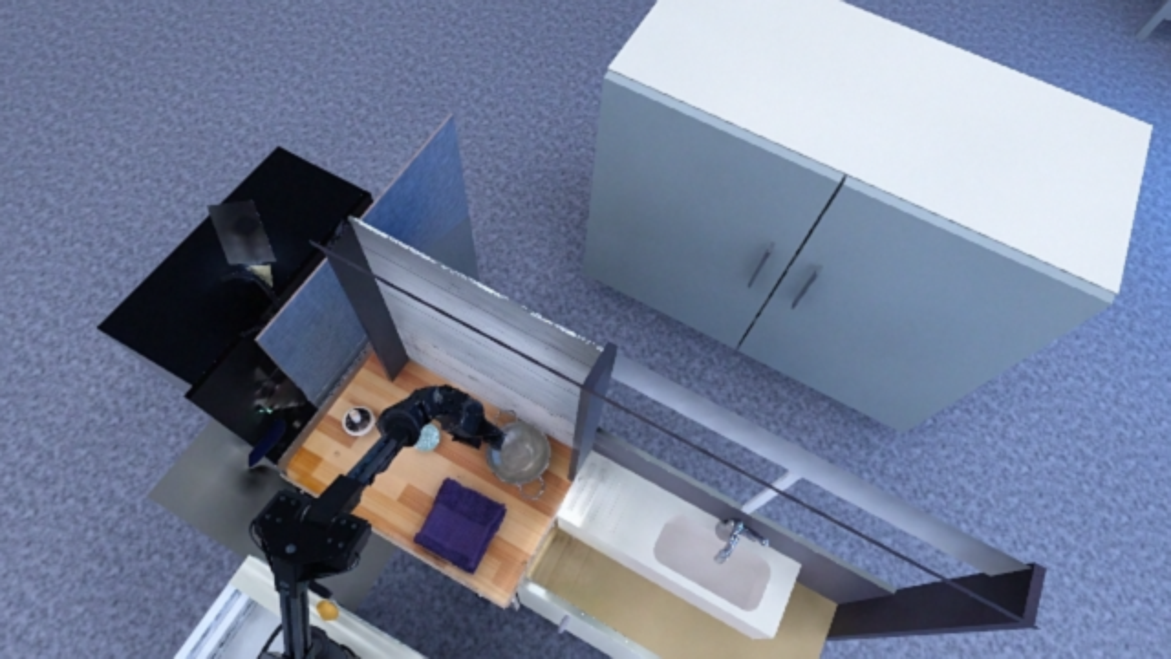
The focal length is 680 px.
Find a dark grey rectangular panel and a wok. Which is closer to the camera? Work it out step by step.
Dark grey rectangular panel: pixel (238, 233), depth ≈ 119.8 cm
Wok: pixel (533, 456), depth ≈ 107.5 cm
Depths: 107.5 < 119.8
Answer: wok
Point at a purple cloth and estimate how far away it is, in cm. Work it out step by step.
Pixel: (460, 522)
Endpoints: (443, 557), (477, 492)
Span in the image = √((477 − 443)² + (557 − 492)²) = 73 px
True span ≈ 10.6 cm
Distance from the camera = focal length × true span / span in the image = 680 × 10.6 / 73 = 98.7 cm
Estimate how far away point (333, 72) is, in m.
2.11
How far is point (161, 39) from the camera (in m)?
2.13
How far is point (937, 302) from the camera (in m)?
1.24
